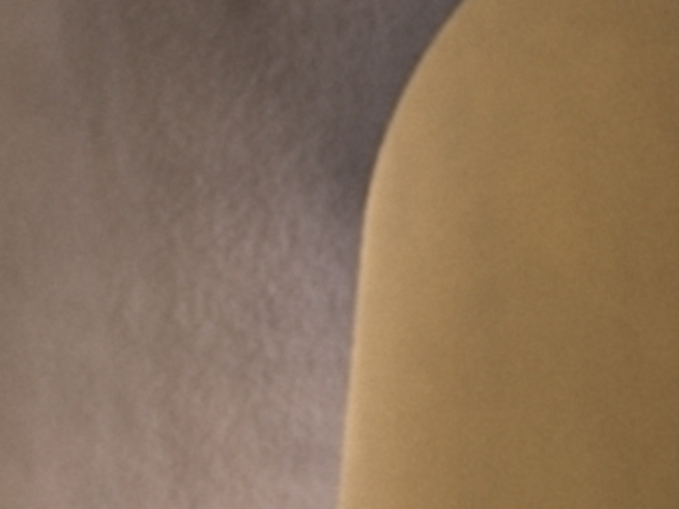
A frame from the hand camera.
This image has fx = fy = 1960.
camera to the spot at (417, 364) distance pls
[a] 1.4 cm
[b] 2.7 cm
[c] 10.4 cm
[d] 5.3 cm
c
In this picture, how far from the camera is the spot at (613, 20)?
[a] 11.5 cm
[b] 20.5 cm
a
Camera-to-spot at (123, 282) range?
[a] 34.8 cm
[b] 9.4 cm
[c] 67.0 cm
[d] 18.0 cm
d
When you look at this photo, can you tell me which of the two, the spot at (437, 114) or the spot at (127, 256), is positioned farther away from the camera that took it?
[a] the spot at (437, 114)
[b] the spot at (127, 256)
b
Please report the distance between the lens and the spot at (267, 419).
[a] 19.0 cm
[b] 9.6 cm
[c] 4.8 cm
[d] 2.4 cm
a
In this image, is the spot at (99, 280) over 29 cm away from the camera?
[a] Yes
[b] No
b
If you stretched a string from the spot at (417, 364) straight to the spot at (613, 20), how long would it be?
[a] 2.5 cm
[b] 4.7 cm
a
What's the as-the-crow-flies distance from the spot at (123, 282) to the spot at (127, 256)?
0.3 cm
